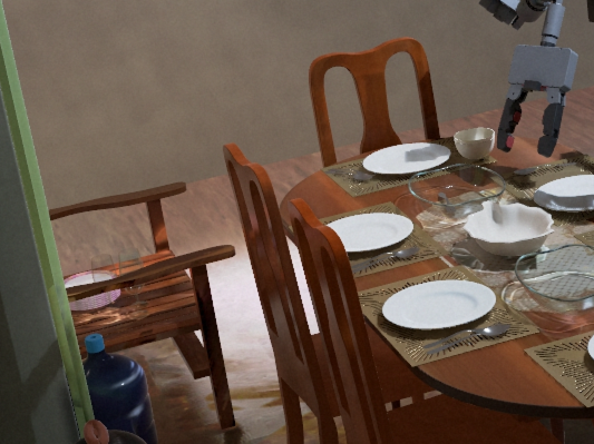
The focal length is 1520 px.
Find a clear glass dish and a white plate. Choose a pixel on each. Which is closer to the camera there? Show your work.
Clear glass dish: at (469, 185), depth ≈ 423.8 cm
White plate: at (475, 302), depth ≈ 351.5 cm
Compare the depths: 351.5 < 423.8
Closer: white plate
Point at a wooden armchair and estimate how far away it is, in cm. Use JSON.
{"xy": [194, 305], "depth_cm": 483.3}
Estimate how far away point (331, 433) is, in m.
3.961
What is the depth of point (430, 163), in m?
4.481
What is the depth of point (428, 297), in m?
3.588
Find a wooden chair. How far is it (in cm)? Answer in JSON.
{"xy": [380, 127], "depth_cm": 471.2}
